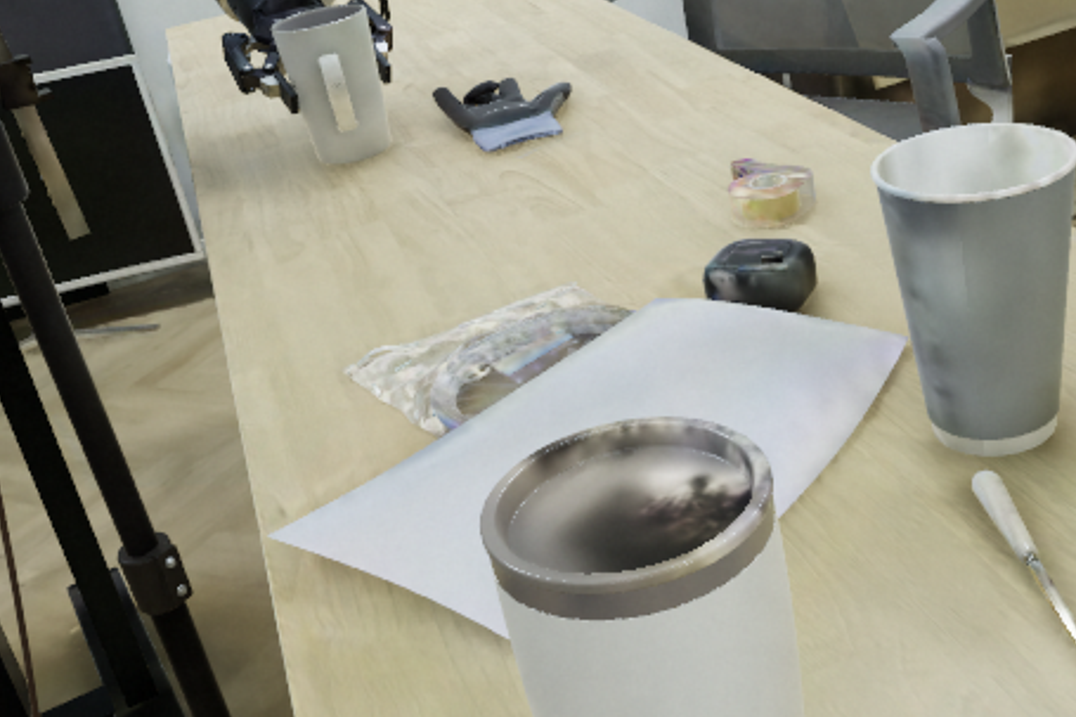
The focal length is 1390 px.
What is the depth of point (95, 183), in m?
2.731
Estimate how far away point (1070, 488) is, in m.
0.615
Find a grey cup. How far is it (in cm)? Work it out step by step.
Pixel: (984, 382)
Edge pixels: (952, 449), (978, 123)
Size in the image = sqrt((978 - 952)^2 + (449 - 123)^2) = 327 px
Actual size: about 15.4 cm
Depth = focal length * actual size / size in the image = 1390 * 15.4 / 327 = 65.5 cm
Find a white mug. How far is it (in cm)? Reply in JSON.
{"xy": [339, 67], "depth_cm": 117.5}
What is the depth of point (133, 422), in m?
2.431
